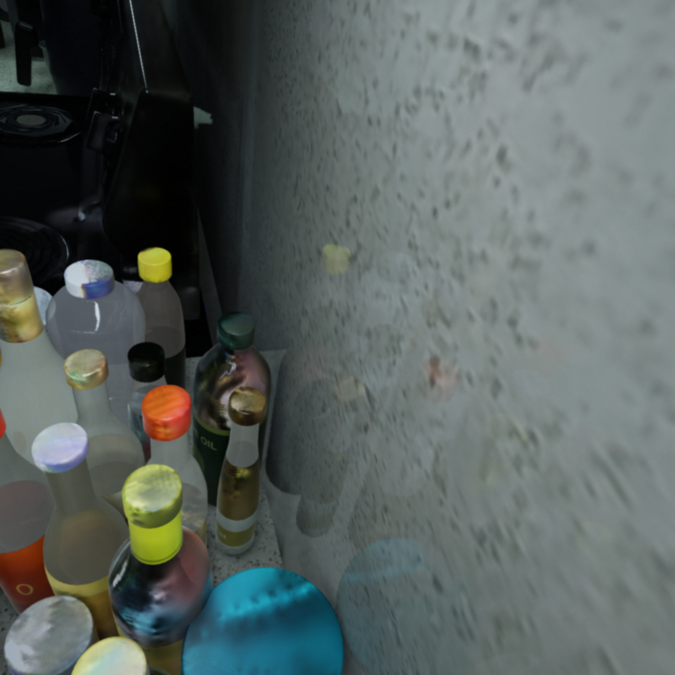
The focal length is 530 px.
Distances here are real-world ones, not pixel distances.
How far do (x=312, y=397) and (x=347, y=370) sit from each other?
79 millimetres

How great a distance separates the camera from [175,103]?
0.492 m

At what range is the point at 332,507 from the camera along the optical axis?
0.354m

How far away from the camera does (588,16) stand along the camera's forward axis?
12.8 cm

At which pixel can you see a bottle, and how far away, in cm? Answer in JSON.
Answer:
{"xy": [241, 513], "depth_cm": 47.0}

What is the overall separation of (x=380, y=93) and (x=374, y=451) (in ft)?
0.566

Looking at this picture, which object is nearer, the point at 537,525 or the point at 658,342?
the point at 658,342

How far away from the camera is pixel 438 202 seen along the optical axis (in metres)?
0.198

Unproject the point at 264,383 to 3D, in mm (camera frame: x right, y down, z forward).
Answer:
(-63, 39, 458)

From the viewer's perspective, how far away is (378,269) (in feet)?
0.833

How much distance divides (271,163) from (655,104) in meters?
0.362

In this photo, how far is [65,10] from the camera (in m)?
1.092

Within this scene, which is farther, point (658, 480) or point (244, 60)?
point (244, 60)

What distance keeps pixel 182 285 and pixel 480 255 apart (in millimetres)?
514

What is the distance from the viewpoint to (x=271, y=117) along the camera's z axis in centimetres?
42.8

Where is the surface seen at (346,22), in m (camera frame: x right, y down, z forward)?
(0.004, -0.158, 0.268)

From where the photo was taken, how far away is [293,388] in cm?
42.8

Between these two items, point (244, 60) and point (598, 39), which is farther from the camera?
point (244, 60)
